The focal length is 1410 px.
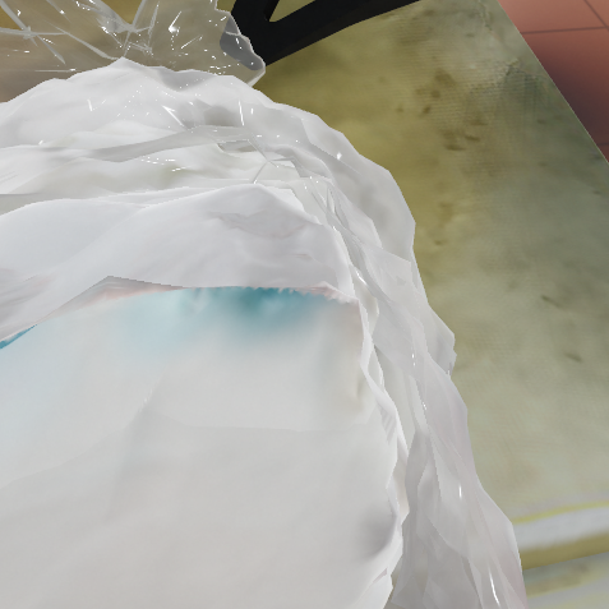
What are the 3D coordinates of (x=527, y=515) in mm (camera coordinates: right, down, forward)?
(50, 47, 316)

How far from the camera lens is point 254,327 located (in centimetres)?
15.8

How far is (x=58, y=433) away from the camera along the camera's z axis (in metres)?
0.16

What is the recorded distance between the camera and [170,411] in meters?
0.17

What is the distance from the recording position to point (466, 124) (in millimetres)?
416

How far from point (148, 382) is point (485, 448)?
0.587 feet

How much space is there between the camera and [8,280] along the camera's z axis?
6.95 inches

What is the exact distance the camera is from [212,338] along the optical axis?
15.9 cm

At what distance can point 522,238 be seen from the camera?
15.09 inches

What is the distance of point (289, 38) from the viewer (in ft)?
1.33

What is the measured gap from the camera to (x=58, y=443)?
16.0 cm

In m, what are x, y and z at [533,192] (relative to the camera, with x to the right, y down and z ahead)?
(0.065, -0.032, 0.398)

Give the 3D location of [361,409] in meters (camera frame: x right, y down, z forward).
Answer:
(0.007, 0.013, 0.171)
